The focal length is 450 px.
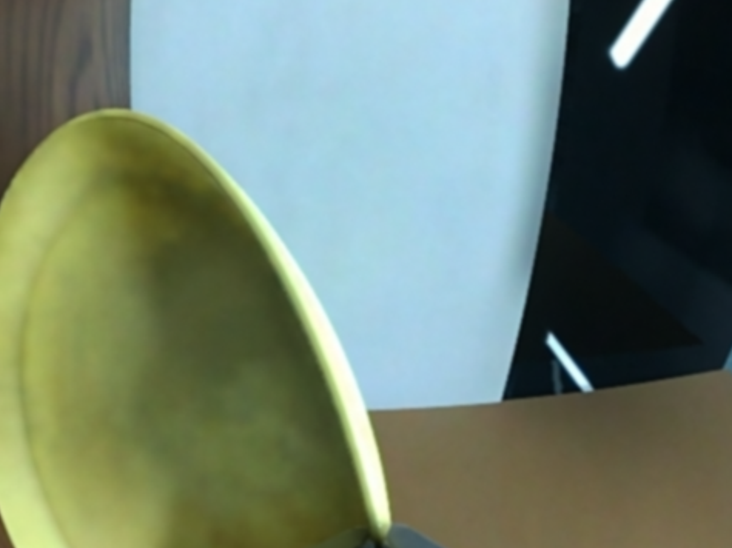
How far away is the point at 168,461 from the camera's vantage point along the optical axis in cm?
10.3

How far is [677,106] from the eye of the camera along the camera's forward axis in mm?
380

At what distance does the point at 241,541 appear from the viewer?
92 millimetres

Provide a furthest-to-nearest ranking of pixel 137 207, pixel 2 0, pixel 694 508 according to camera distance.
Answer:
pixel 694 508, pixel 2 0, pixel 137 207

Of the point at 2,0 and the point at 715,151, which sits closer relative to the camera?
the point at 2,0

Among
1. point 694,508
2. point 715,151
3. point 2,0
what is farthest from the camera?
point 715,151

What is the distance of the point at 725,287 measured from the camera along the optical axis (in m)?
0.490

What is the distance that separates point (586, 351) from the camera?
0.520m

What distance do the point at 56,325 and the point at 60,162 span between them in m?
0.056

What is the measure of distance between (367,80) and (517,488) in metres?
0.395

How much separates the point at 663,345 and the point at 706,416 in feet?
0.405

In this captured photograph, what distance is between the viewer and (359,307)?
0.431m

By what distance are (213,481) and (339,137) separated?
308 mm

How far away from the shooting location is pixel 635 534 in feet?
1.040

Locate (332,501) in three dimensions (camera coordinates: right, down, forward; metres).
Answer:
(-0.007, 0.045, 0.082)

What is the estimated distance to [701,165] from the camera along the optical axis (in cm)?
41.0

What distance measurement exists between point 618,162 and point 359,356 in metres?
0.340

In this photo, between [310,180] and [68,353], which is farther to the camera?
[310,180]

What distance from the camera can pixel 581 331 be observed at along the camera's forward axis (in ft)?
1.655

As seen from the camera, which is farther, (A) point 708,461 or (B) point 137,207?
(A) point 708,461

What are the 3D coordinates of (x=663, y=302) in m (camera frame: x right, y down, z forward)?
(0.383, 0.043, 0.493)

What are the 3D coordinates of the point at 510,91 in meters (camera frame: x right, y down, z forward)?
(0.121, -0.153, 0.342)

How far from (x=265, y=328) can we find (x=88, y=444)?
3.47 inches
